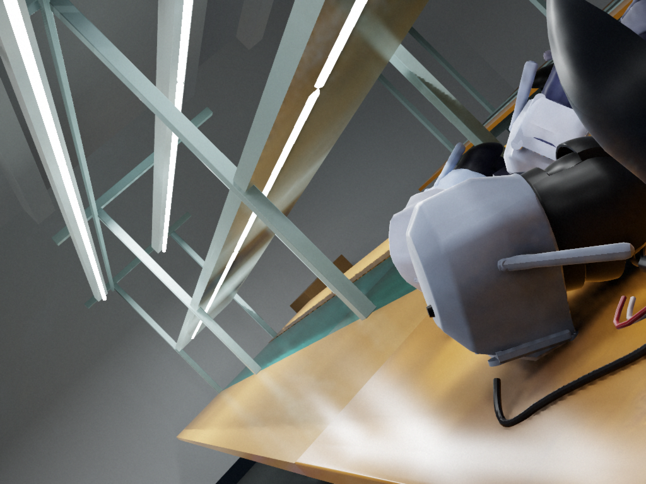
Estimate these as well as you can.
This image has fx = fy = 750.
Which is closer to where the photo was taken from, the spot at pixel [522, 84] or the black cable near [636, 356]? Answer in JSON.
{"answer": "black cable near [636, 356]"}
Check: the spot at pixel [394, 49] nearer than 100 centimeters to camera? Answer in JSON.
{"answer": false}
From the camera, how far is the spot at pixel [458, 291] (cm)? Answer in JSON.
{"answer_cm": 53.3}
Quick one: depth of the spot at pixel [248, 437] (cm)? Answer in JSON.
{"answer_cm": 168.4}
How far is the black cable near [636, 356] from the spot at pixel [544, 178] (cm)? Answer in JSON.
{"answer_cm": 16.6}
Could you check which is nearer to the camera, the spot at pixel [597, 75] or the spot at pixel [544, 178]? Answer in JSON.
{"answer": "spot at pixel [597, 75]"}
